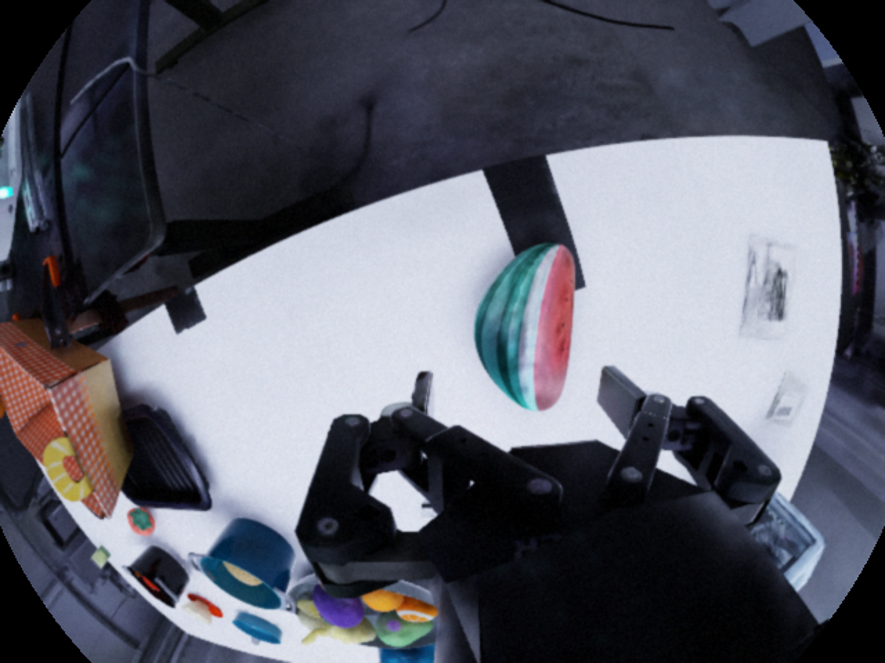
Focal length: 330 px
> What's the end-to-end length of the watermelon slice @ (x=517, y=300)? Use a full sentence.
Judging from the image, the watermelon slice @ (x=517, y=300) is about 109 millimeters long.
> Give me the width of the watermelon slice @ (x=517, y=300), please. Use a full sentence.
Edge to edge, the watermelon slice @ (x=517, y=300) spans 69 millimeters.
> How far does the camera sit from the clear packet @ (x=768, y=315)? Use a full sentence.
Along the camera's viewing axis, the clear packet @ (x=768, y=315) is 257 millimeters out.
> From the camera, how far is the orange checkered basket @ (x=82, y=427)? Use a full sentence.
The estimated depth of the orange checkered basket @ (x=82, y=427) from the camera is 179 millimeters.
> Which is the far one, the watermelon slice @ (x=517, y=300) or the black baking tray @ (x=169, y=471)? Use a full sentence.
Looking at the watermelon slice @ (x=517, y=300) and the black baking tray @ (x=169, y=471), the one further back is the black baking tray.
